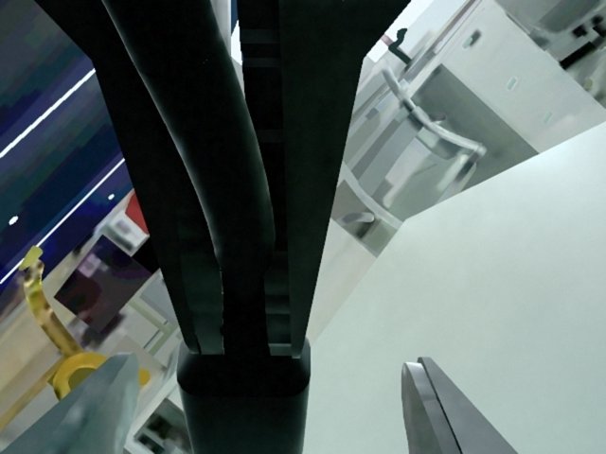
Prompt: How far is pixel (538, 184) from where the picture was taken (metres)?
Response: The camera is 0.539 metres from pixel (538, 184).

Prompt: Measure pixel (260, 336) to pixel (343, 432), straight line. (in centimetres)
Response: About 46.5 centimetres.

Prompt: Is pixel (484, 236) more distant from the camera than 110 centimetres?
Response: no

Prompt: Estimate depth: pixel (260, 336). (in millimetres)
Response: 61 millimetres from the camera.

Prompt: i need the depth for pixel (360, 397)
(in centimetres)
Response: Close to 52.4 centimetres.

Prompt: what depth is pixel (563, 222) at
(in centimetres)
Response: Roughly 44.4 centimetres.

